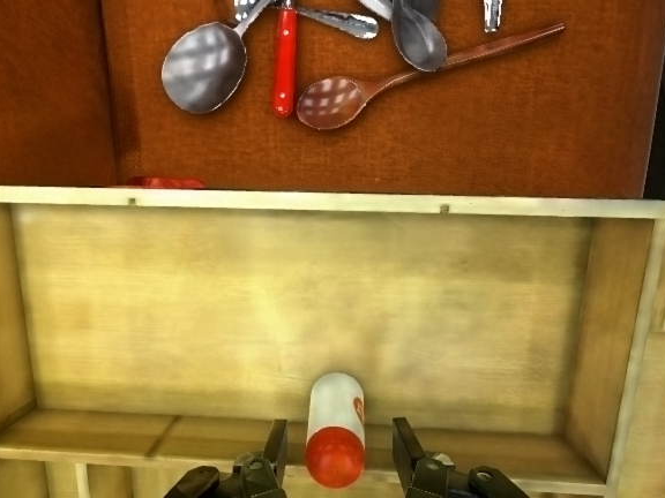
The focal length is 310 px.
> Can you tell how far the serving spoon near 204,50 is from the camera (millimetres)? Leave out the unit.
275
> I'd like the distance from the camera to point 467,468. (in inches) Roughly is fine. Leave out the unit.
7
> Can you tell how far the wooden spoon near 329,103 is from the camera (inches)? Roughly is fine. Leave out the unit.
11
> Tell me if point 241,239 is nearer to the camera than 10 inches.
Yes
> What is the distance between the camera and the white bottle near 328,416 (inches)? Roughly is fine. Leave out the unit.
6
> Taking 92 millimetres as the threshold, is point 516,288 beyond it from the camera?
Yes
